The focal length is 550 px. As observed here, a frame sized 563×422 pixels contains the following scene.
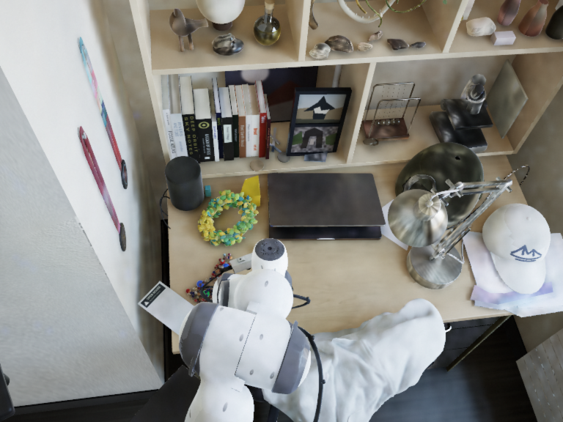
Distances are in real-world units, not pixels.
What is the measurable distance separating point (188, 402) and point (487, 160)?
127.0cm

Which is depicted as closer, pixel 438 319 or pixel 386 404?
pixel 438 319

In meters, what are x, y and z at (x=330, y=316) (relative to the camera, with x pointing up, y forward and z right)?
(-0.303, 1.579, 0.141)

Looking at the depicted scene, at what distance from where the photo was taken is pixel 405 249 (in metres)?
1.708

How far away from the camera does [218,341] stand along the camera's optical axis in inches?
33.52

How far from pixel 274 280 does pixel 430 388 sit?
61.50 inches

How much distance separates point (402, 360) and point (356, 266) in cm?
41.3

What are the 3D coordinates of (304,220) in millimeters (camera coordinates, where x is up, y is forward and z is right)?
(-28, 1661, 70)

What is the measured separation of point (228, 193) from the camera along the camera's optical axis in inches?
67.49

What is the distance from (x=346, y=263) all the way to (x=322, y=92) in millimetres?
520

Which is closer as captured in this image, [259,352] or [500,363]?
[259,352]

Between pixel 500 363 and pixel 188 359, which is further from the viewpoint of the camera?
pixel 500 363

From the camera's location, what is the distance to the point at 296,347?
86.3 centimetres

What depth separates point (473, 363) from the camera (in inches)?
90.85

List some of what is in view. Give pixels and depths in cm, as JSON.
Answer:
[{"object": "laptop", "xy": [298, 201], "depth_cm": 171.8}, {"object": "black cylindrical speaker", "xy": [189, 179], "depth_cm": 161.8}, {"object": "white cap", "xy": [517, 226], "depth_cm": 163.5}, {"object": "animal figurine", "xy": [178, 23], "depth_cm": 133.9}, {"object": "small white box", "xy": [495, 38], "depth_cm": 148.7}, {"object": "silver desk lamp", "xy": [419, 220], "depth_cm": 126.2}]

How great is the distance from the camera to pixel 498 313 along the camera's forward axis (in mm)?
1610

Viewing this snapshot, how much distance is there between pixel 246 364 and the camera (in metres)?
0.848

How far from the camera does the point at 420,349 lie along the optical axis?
4.365 feet
